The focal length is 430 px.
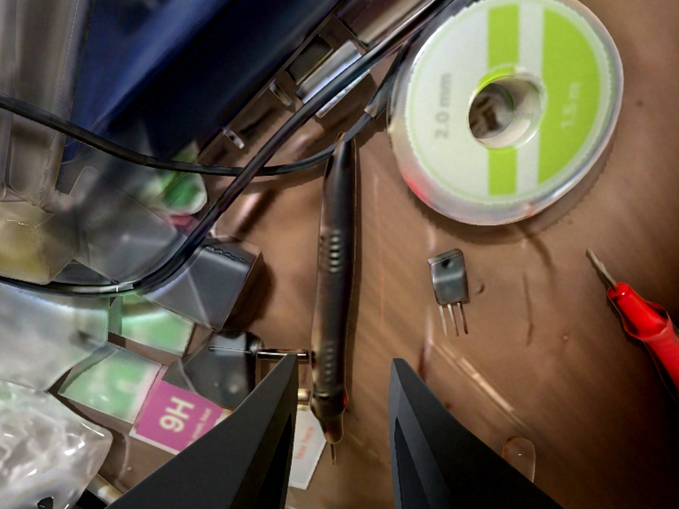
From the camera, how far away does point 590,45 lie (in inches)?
4.16

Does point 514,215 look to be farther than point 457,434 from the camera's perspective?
Yes

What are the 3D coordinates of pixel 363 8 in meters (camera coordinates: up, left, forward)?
(0.066, -0.007, 0.115)

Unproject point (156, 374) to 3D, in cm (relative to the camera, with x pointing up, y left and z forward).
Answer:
(-4.4, 6.8, 15.7)

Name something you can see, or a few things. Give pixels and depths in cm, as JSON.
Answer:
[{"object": "small transistor", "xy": [455, 286], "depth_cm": 14.1}, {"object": "solder wick roll", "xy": [545, 94], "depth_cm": 11.0}, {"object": "black cable", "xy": [227, 198], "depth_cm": 12.1}, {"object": "black multimeter probe", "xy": [335, 293], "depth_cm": 13.5}]

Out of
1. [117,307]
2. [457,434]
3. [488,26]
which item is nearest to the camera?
[457,434]

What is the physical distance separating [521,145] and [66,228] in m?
0.127

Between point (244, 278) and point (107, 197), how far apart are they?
0.045m

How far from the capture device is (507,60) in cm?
10.7

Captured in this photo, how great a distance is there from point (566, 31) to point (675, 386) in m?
0.125

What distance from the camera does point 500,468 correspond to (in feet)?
0.207

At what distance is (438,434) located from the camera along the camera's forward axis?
72mm

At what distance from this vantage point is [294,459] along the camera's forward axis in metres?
0.172

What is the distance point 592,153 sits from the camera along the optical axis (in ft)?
0.376

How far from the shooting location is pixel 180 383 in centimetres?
14.7

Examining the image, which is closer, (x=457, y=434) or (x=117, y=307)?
(x=457, y=434)

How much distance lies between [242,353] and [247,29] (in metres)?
0.097

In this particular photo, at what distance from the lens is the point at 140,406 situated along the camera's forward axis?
0.163 meters
